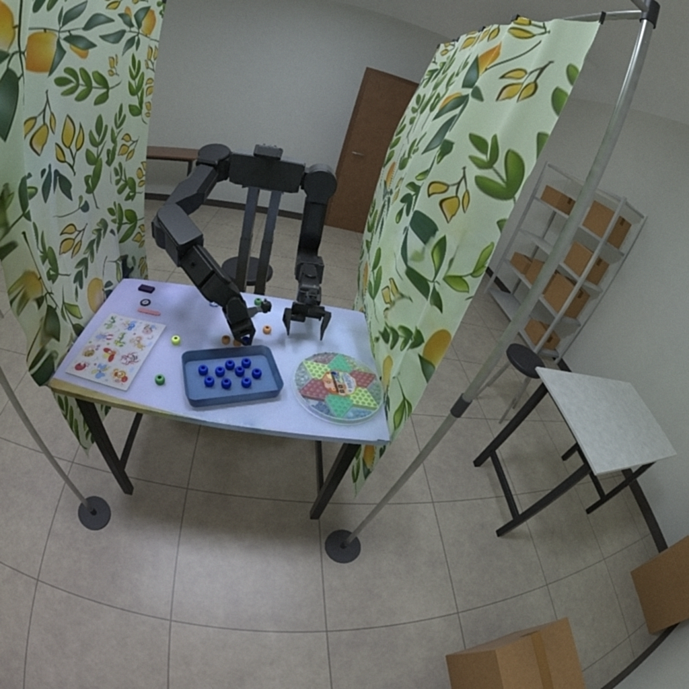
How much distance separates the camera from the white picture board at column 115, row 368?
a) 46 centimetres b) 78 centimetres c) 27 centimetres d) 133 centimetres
b
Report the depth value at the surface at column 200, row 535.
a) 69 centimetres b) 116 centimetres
b
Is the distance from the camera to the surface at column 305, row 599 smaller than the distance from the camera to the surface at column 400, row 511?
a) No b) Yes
b
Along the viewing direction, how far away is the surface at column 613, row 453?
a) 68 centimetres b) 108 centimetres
b
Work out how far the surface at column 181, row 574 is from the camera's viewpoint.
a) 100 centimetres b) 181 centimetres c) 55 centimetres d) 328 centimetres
a
